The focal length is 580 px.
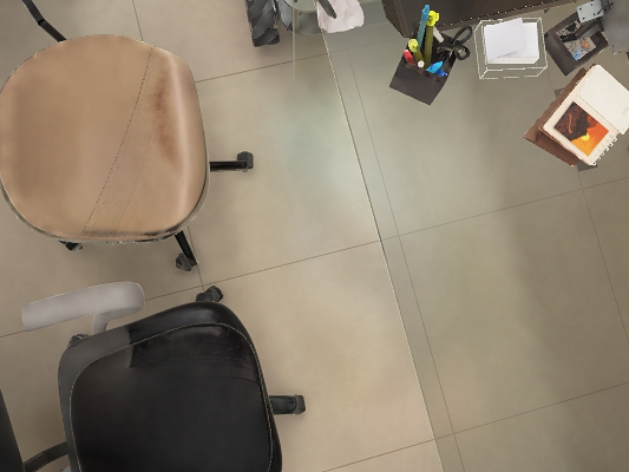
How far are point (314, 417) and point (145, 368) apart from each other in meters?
0.66

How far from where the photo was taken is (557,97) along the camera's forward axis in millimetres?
1002

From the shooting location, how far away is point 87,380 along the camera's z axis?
1151mm

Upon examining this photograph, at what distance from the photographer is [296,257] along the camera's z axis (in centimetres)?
171.0

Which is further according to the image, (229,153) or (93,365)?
(229,153)

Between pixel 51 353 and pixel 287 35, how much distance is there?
1.16 metres

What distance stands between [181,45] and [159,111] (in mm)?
648

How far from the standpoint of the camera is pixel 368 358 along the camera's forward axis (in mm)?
1684

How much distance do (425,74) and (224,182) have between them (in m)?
0.94

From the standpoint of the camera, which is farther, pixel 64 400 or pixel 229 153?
pixel 229 153

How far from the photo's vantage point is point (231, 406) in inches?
45.06

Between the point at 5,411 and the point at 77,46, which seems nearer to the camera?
the point at 5,411

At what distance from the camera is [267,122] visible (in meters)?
1.75

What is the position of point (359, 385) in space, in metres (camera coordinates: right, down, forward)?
(0.131, 0.434, 1.674)

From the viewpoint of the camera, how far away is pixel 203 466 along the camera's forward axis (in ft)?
3.71

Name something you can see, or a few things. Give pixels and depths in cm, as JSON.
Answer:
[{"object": "white note sheet", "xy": [495, 34], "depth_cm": 97.3}, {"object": "tan chair", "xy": [119, 100], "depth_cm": 120.1}, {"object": "desk calendar", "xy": [567, 126], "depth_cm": 94.8}, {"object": "dark paper clip box", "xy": [598, 39], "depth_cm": 98.2}, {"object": "clear note holder", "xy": [516, 70], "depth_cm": 97.5}]

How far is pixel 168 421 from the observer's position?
113.5 cm

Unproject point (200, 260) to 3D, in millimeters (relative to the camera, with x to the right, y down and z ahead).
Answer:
(-333, 71, 1700)
